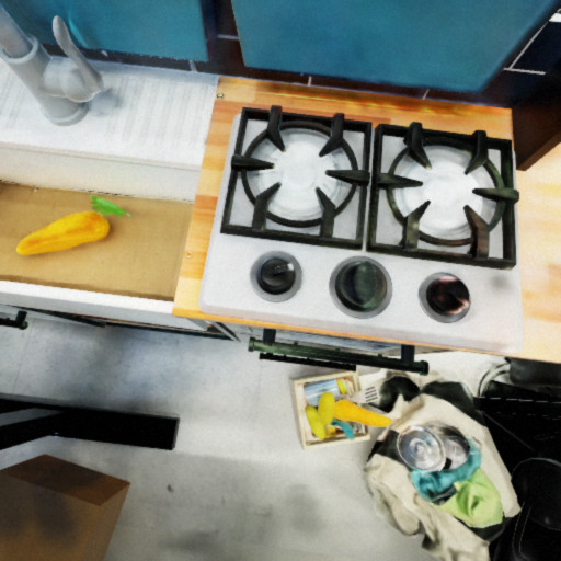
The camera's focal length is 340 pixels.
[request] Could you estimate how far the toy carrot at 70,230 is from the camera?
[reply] ~404 mm.
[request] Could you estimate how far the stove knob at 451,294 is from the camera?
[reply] ~301 mm.
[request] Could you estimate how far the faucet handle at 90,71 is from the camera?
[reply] ~317 mm.
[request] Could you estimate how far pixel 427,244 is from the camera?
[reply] ~331 mm.
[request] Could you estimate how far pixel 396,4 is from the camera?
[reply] ~259 mm.
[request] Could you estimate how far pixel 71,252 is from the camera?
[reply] ~429 mm.
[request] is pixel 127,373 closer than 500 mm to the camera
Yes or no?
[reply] No.
